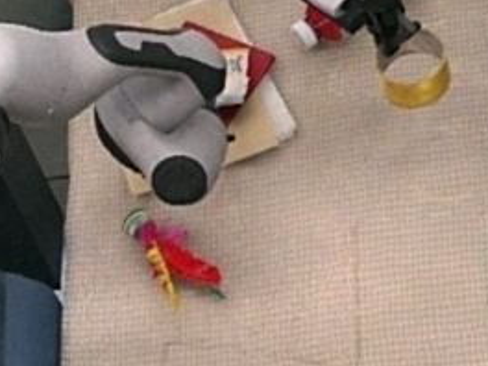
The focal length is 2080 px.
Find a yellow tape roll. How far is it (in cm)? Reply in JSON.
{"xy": [429, 95], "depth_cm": 260.8}
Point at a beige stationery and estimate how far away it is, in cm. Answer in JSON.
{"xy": [267, 104], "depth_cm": 292.3}
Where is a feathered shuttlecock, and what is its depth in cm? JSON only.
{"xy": [143, 230], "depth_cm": 284.1}
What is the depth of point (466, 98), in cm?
284.3
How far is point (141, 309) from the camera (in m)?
2.80
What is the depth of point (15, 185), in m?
3.07
